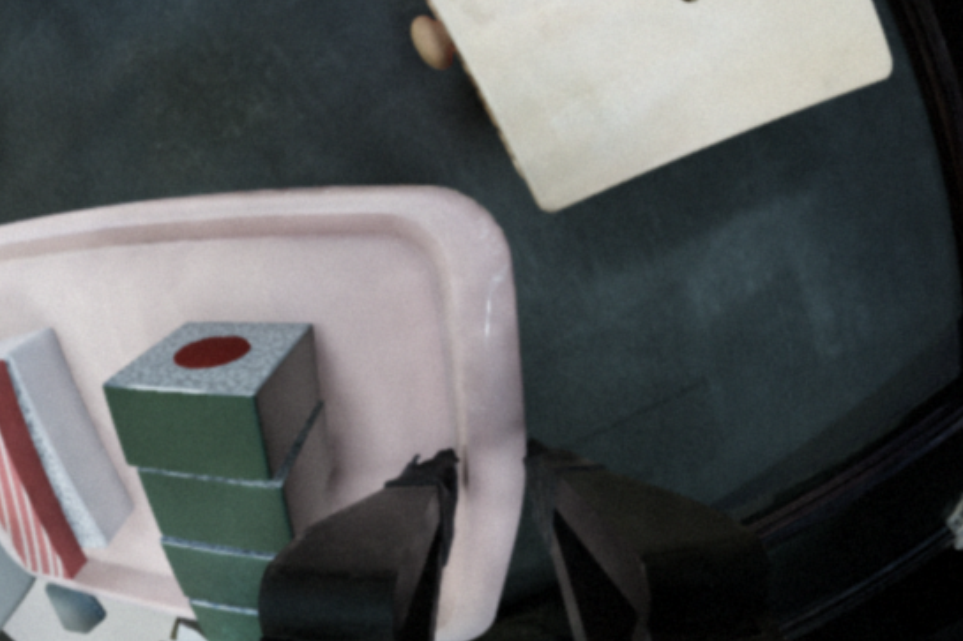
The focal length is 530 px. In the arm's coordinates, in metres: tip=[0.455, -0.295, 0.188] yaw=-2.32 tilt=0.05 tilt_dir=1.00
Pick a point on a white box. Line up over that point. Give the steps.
White box: at (552, 64)
Where the gripper would land: (489, 285)
Offset right in the picture ≈ 0.019 m
Offset up in the picture ≈ 0.105 m
Picture right, in the arm's axes = (cos(yaw), sin(yaw)) = (cos(-2.32), sin(-2.32)) = (-0.681, -0.732)
Picture up, in the arm's axes = (-sin(yaw), cos(yaw)) = (0.732, -0.681)
Move = offset right · picture right + offset up · picture up = 0.019 · (-0.681, -0.732) + 0.105 · (0.732, -0.681) = (0.064, -0.085) m
Goal = tip + move = (0.455, -0.295) + (0.064, -0.085) = (0.519, -0.380) m
Length of the move = √(0.064² + (-0.085)²) = 0.106 m
Already lined up (within 0.02 m)? 0.106 ≥ 0.02, so no
